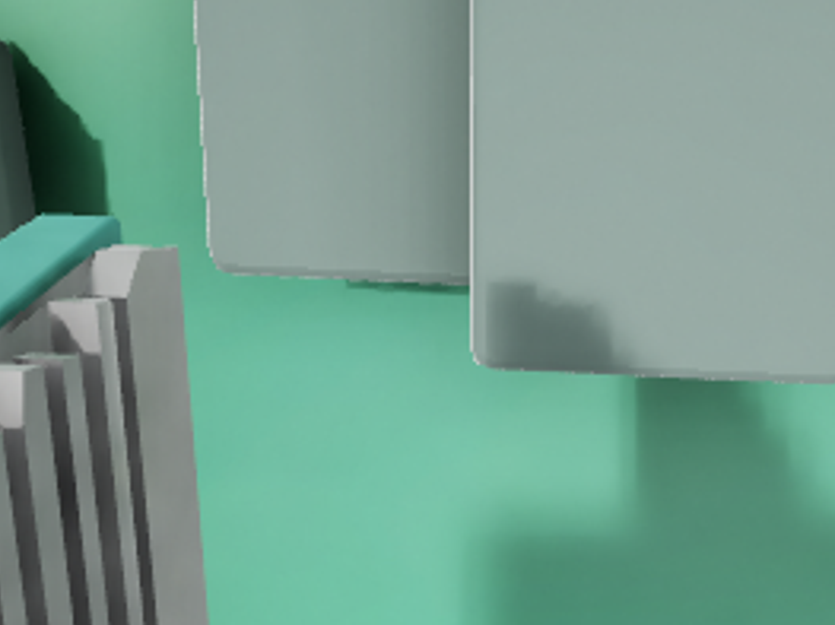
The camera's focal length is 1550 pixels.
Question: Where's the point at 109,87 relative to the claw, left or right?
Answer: My answer: left.

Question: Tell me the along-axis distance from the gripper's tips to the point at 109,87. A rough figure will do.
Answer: 4 inches or so.

